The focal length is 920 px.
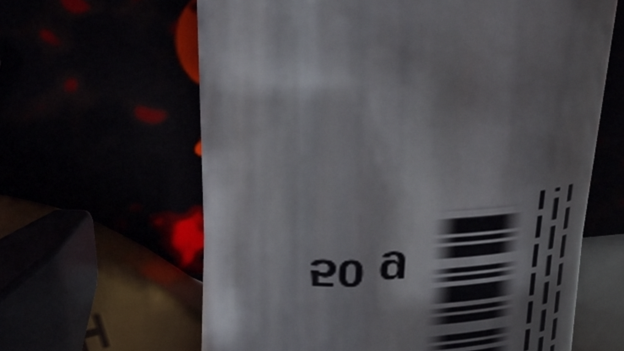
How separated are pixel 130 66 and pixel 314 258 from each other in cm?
4.4

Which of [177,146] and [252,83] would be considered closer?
[252,83]

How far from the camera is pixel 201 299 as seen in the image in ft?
0.494

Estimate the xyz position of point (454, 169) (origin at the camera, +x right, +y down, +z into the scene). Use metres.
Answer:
(0.018, -0.001, 0.115)

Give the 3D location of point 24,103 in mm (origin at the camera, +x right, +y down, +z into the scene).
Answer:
(-42, -11, 137)

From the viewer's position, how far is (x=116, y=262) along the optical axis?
140 mm

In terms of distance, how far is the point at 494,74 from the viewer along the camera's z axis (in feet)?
0.371

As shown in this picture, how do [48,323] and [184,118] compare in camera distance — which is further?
[184,118]

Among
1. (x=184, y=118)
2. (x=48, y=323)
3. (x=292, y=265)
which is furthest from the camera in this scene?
(x=184, y=118)

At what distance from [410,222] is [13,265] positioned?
0.159ft

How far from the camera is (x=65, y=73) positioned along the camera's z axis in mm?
137

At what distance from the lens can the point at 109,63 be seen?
0.451ft

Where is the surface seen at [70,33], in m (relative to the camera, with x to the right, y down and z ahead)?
(-0.035, -0.021, 0.134)

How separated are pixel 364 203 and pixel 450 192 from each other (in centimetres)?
1.1

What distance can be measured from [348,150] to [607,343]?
107mm

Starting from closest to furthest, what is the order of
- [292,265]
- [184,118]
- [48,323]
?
[48,323], [292,265], [184,118]

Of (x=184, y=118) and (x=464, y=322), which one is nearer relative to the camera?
(x=464, y=322)

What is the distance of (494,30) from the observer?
11.1cm

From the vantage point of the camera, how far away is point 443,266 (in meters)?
0.119

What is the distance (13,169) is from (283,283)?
0.050 metres

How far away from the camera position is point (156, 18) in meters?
0.136

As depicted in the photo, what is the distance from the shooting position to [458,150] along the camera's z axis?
115 millimetres

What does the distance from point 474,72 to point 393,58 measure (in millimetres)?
11
